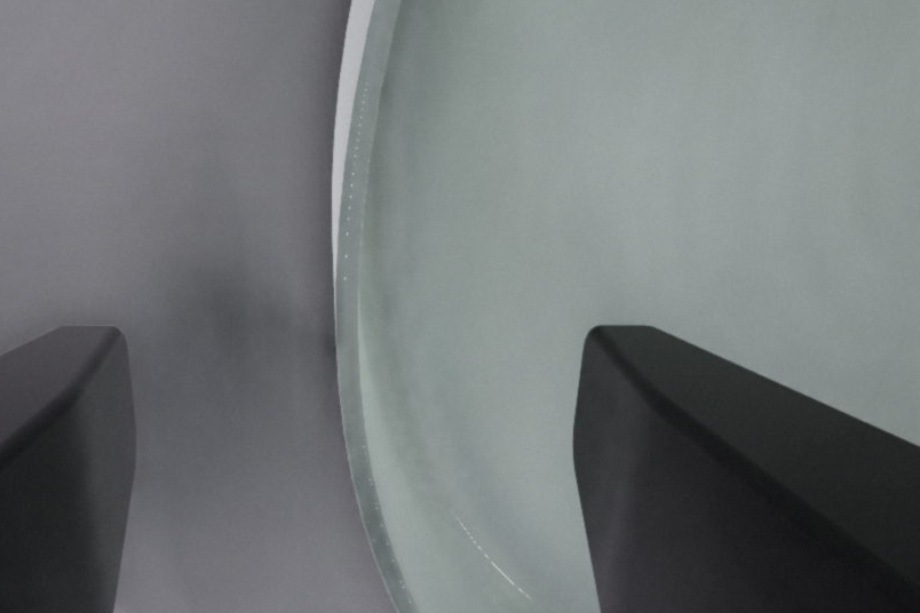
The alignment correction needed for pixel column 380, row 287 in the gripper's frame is 0.1 inches right and 0.4 inches down.
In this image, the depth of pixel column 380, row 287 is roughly 4.3 inches.
